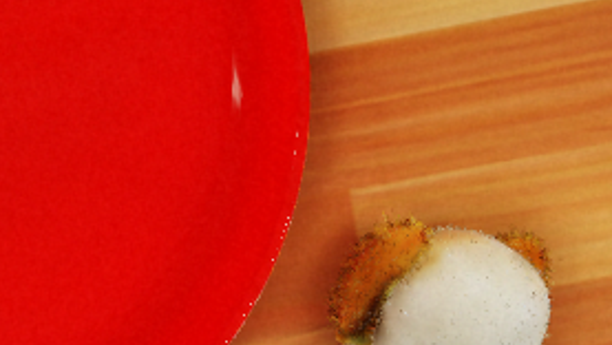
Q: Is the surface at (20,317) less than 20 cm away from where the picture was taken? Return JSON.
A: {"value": false}
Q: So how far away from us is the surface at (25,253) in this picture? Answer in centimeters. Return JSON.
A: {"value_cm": 31.7}
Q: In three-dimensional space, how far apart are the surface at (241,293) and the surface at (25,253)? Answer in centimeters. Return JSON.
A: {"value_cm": 4.5}
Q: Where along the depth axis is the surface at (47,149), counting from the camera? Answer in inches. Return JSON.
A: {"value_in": 12.1}
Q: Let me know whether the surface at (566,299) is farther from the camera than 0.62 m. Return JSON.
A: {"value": false}
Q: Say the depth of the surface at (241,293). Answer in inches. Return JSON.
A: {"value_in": 12.1}
